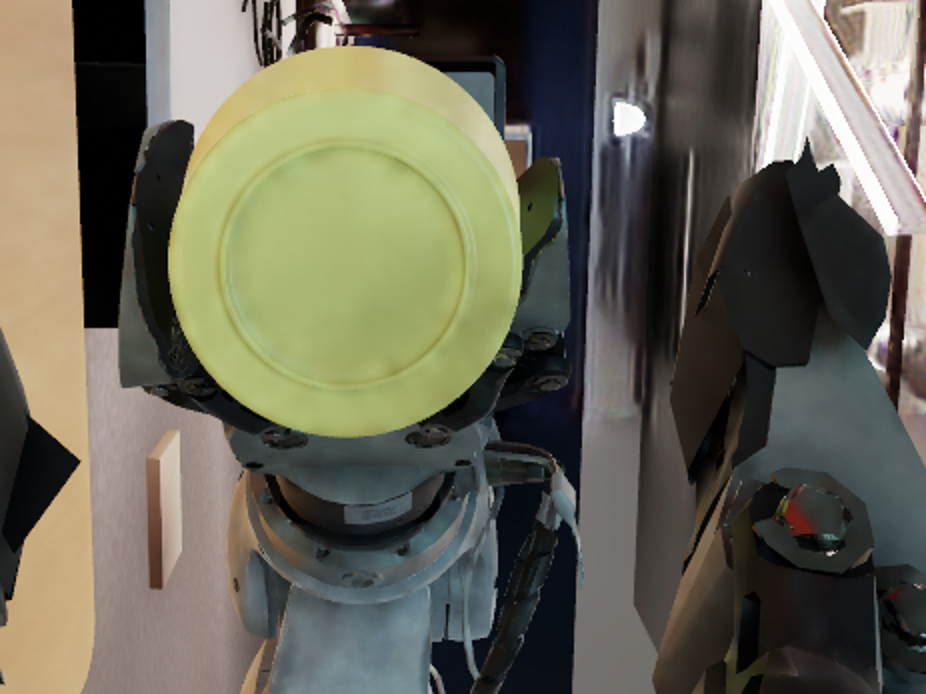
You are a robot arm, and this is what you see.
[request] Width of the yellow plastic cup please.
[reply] 5.2 centimetres
